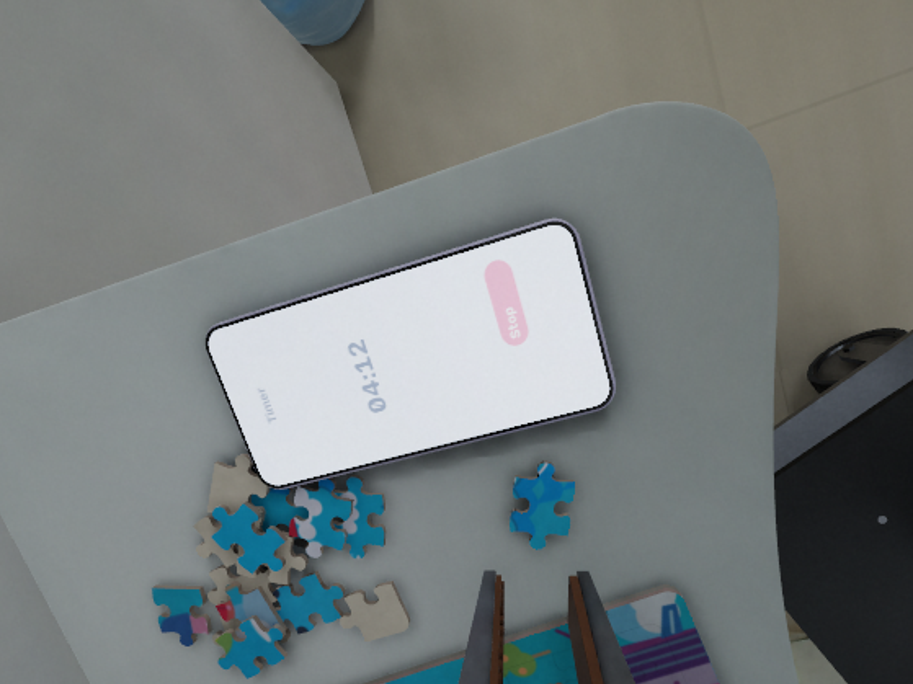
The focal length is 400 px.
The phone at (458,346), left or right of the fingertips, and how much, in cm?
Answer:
Left: 3.1 cm.
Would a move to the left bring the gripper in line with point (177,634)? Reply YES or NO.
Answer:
YES.
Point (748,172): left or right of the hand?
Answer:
Right.
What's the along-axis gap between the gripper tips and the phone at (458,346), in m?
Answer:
0.038 m.
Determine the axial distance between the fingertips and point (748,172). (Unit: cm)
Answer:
4.0 cm.
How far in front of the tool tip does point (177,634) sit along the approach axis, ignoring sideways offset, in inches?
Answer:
2.4 in.
